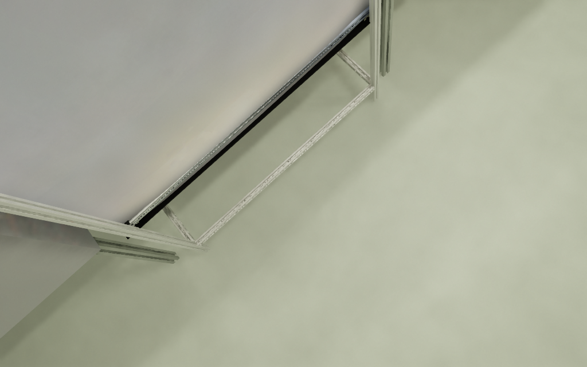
What's the range from the camera to pixel (142, 102)? Measure in m. A rough figure will do. Format: JSON
Answer:
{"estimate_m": 1.1}
How far from the camera would you say pixel (384, 2) is? Measure in m. A rough figure will do. Format: JSON
Answer:
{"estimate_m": 1.7}
Say the depth of pixel (89, 253). Measure in m. A rough figure will do. Format: JSON
Answer:
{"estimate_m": 1.5}
